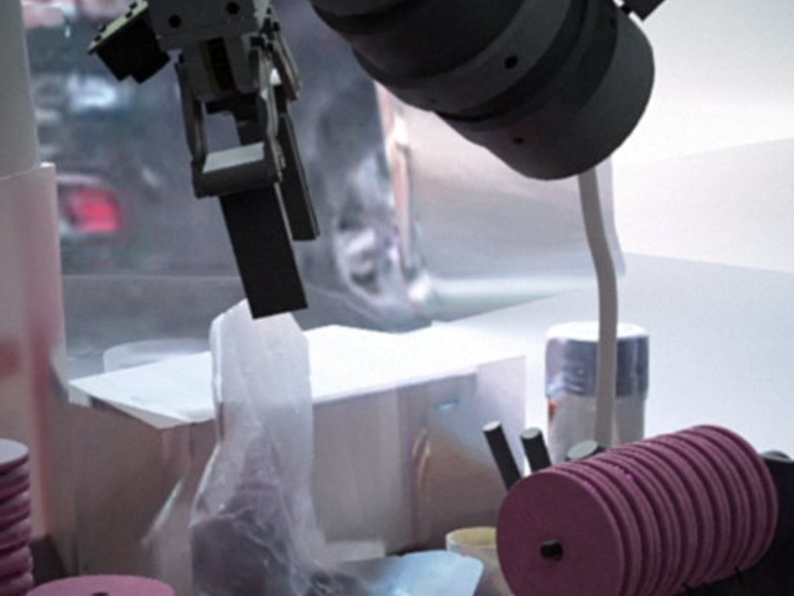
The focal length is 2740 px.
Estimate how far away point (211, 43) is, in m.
1.071
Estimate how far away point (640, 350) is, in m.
1.923
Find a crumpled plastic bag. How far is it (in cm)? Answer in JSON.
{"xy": [293, 592], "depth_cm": 180.5}
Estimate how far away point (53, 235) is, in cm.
196.5
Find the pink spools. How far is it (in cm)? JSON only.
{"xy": [642, 529], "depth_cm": 147.1}
